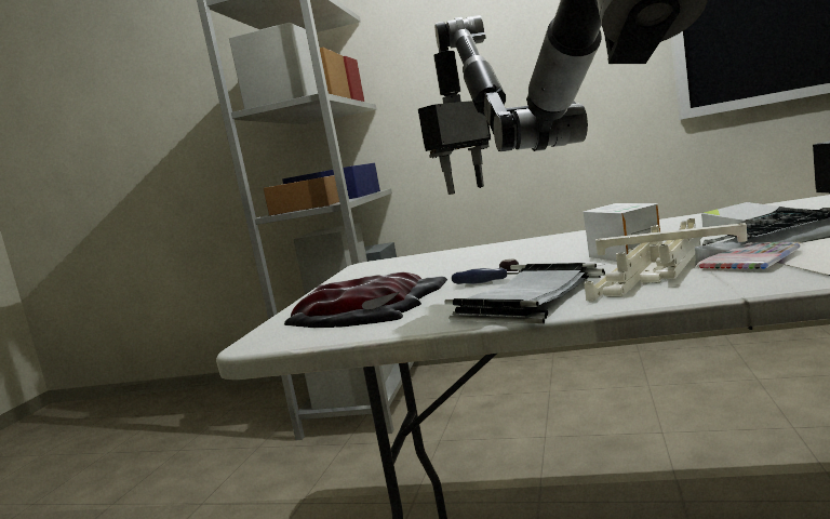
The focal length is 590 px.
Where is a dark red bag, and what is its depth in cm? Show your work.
Position in the image: (364, 300)
Endpoints: (292, 309), (434, 291)
Size in pixels = sqrt((434 - 292)**2 + (309 - 291)**2) = 143 px
True size ~ 30.7 cm
Distance = focal length * true size / size in pixels = 590 * 30.7 / 143 = 126.7 cm
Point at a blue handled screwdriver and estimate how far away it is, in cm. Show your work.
Position in the image: (493, 274)
Endpoints: (451, 276), (506, 276)
Size in pixels = 506 - 451 = 55 px
True size ~ 11.8 cm
Distance = focal length * true size / size in pixels = 590 * 11.8 / 55 = 126.6 cm
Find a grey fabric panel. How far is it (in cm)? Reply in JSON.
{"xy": [524, 284], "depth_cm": 109.9}
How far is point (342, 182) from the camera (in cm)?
222.2
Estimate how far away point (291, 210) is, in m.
2.333
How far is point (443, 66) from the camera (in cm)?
113.5
